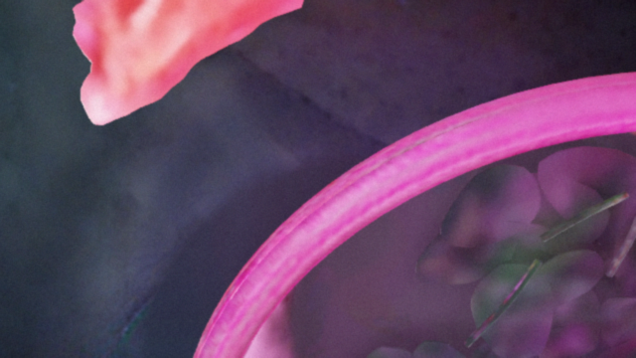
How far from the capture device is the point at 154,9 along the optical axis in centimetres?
12.8

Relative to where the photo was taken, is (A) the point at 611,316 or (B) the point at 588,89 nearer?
(B) the point at 588,89

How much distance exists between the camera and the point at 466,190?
0.263m

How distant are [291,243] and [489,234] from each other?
134mm

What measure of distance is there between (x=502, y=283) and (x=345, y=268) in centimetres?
8.6

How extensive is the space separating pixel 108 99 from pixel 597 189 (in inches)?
9.54

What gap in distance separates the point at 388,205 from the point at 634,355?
9.33 inches

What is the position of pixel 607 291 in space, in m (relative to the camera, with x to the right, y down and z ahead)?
(0.160, 0.062, 0.300)

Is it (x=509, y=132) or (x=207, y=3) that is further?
(x=509, y=132)

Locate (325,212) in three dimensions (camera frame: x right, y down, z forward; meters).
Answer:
(0.002, 0.011, 0.179)

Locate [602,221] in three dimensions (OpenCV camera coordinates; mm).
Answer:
(145, 21, 275)

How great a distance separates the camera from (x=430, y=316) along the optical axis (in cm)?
32.4

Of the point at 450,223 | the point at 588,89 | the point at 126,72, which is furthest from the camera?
the point at 450,223

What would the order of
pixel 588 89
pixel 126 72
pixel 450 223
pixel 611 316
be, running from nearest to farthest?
pixel 126 72 < pixel 588 89 < pixel 450 223 < pixel 611 316

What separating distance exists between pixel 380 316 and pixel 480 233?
0.087 metres

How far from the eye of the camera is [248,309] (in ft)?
0.631

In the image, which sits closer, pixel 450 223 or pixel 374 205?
pixel 374 205

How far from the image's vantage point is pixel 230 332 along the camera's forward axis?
196 millimetres

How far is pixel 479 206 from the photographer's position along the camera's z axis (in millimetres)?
269

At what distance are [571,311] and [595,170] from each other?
8.3 centimetres

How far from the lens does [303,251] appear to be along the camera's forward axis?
18.3 centimetres

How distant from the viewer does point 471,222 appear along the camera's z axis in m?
0.271

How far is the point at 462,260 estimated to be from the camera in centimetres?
28.9
